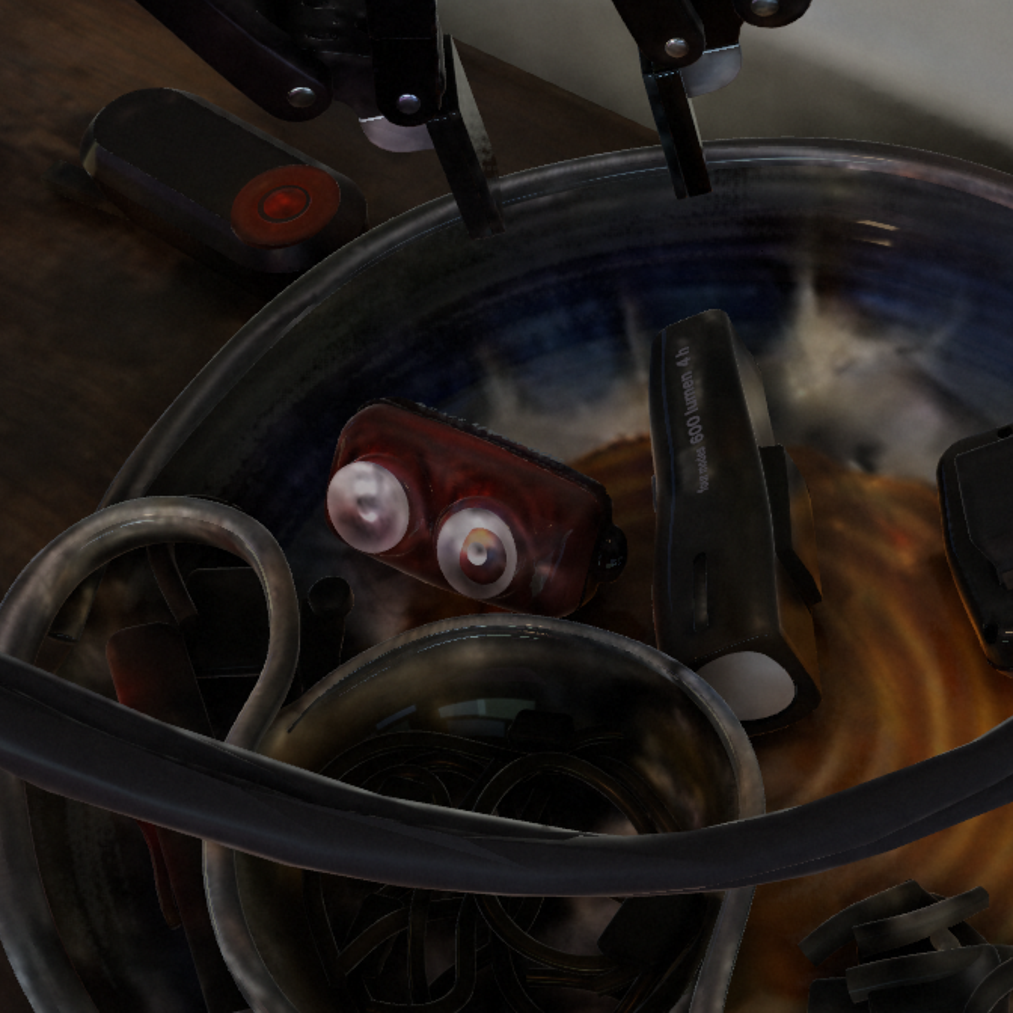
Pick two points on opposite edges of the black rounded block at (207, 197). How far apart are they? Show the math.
True span ≈ 4.0 cm
Edges: (180, 251), (247, 122)
Apparent span = √((247 - 180)² + (251 - 122)²) = 145 px
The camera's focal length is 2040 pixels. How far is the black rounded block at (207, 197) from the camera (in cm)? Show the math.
Depth = focal length × true span / apparent span = 2040 × 4.0 / 145 = 56.3 cm
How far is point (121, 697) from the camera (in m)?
0.418
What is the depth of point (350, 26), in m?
0.367
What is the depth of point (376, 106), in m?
0.375
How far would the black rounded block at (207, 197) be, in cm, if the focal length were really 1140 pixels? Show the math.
Depth = focal length × true span / apparent span = 1140 × 4.0 / 145 = 31.4 cm
